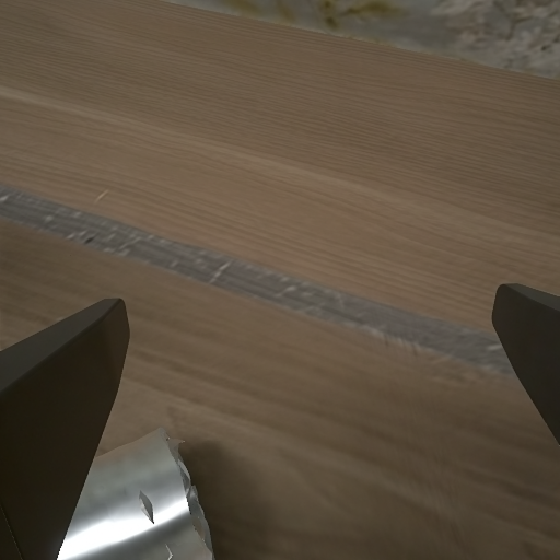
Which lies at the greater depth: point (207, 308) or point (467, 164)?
Point (467, 164)
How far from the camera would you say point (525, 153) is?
33.0 cm
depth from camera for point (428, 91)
36.9 cm
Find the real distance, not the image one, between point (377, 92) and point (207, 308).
22.8 cm
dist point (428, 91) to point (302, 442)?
28.9 cm
